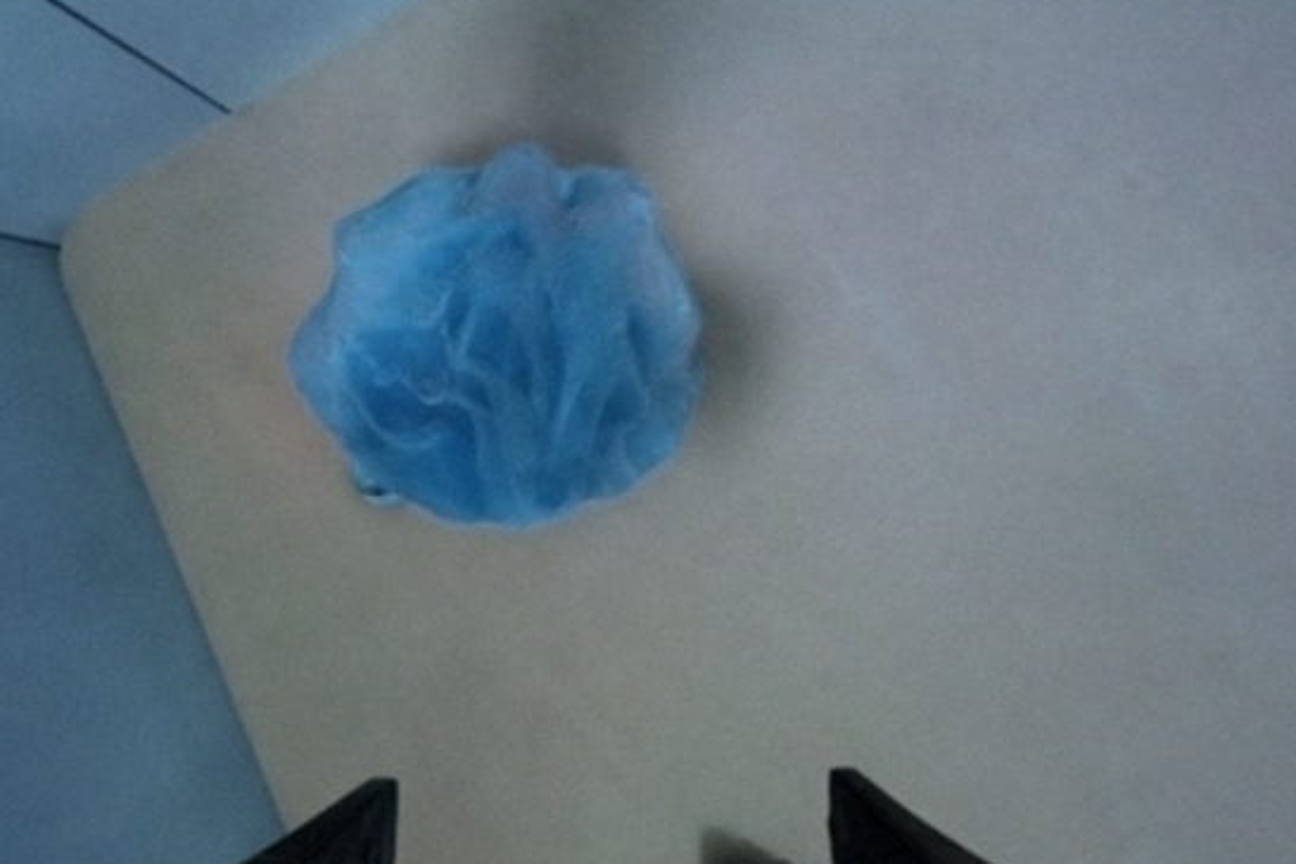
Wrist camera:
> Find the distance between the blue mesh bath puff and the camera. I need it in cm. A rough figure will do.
16 centimetres
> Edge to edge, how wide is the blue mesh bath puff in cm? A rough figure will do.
13 centimetres
